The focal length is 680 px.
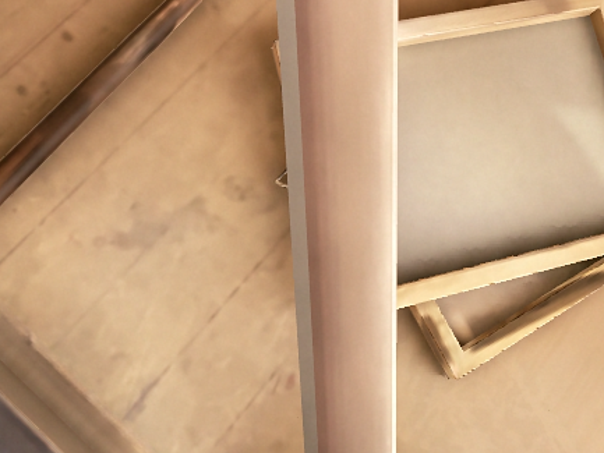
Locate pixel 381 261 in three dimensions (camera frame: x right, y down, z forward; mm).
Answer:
(10, 4, 87)

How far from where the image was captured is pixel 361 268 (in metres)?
0.088

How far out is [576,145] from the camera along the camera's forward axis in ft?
1.328

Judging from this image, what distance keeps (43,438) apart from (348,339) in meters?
0.262

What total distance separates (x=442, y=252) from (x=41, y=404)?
8.83 inches

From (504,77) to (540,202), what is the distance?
80 millimetres

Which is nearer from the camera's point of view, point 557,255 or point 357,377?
point 357,377

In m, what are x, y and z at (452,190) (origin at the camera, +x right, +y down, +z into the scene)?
(0.088, -0.021, 0.389)

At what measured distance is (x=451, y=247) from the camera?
1.259 ft

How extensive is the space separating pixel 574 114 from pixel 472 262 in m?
0.117

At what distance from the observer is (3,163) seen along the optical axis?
0.358 metres

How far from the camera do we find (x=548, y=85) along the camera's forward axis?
0.409 metres

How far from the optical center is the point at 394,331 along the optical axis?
92 mm

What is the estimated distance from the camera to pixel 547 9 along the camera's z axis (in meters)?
0.404

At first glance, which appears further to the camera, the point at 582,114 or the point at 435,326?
the point at 582,114

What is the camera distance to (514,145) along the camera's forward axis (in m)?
0.399

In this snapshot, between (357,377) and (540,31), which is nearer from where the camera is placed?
(357,377)
